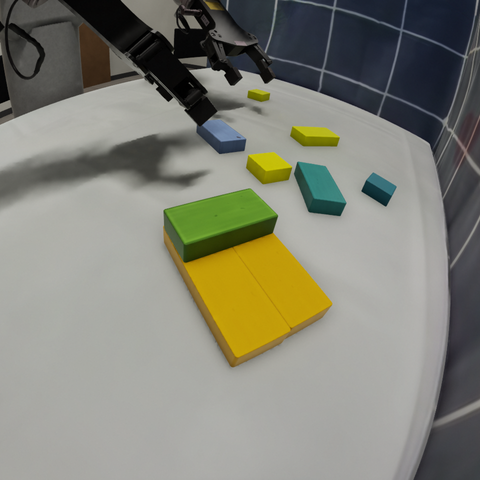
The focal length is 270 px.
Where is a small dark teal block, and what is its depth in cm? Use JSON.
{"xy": [378, 190], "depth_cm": 22.5}
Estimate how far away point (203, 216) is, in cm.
15.0
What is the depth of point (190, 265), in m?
0.143
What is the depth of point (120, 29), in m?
0.134
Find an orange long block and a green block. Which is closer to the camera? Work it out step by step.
Orange long block: at (235, 318), depth ≈ 12.2 cm
Green block: at (203, 224), depth ≈ 14.5 cm
Depths: 12.2 < 14.5
Answer: orange long block
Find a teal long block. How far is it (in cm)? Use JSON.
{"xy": [317, 190], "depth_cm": 20.6}
